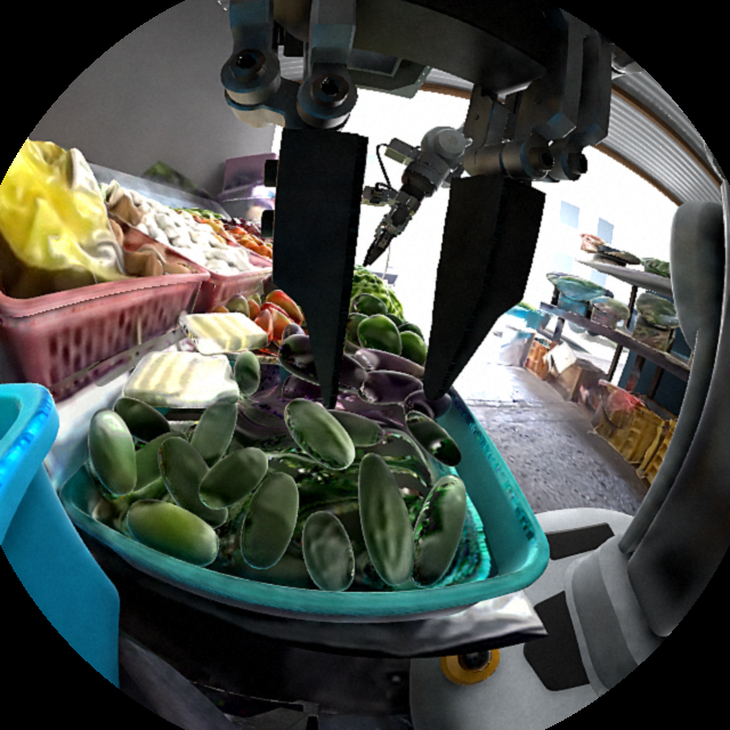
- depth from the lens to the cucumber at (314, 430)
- In camera coordinates, the cucumber at (314, 430) has a depth of 155 mm.
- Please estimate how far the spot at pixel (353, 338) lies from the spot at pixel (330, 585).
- A string stretched from the spot at pixel (353, 338) to the spot at pixel (330, 585) would measure 390 mm.
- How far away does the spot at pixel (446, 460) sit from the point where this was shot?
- The spot at pixel (446, 460) has a depth from the camera of 205 mm.
